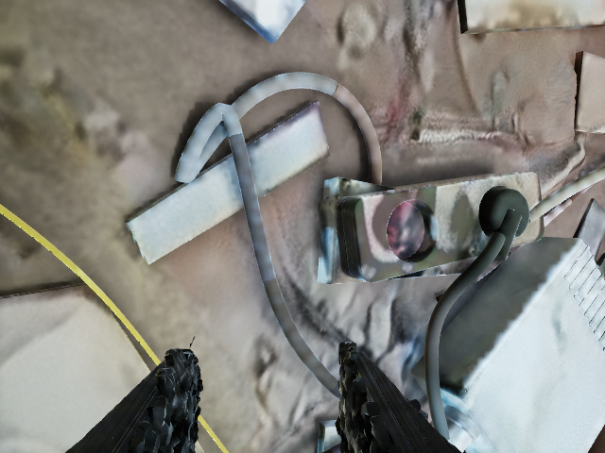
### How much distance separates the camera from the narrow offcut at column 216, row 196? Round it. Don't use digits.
twenty-five centimetres

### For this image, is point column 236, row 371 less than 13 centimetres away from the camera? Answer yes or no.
no

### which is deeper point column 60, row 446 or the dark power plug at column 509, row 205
the dark power plug at column 509, row 205

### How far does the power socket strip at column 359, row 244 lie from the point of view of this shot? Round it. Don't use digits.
twenty-six centimetres

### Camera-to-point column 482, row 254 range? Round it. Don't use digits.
twenty-eight centimetres

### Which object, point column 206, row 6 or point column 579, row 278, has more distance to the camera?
point column 579, row 278

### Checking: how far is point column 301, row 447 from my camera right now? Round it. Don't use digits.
twenty-nine centimetres

